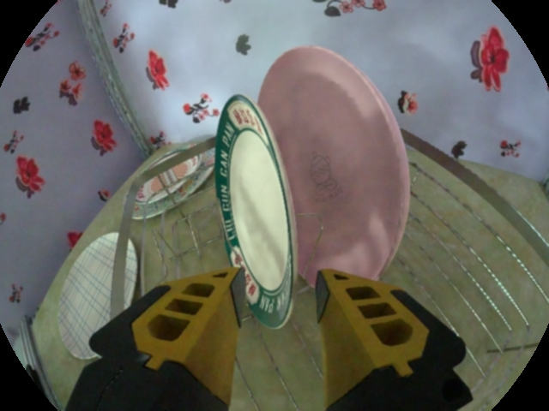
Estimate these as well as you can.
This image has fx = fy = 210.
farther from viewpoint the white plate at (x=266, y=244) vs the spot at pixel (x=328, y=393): the white plate at (x=266, y=244)
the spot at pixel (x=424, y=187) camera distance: 26 cm
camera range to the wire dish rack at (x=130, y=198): 20 cm
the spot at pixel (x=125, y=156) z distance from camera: 56 cm
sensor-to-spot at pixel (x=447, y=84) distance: 21 cm
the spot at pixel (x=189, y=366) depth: 3 cm
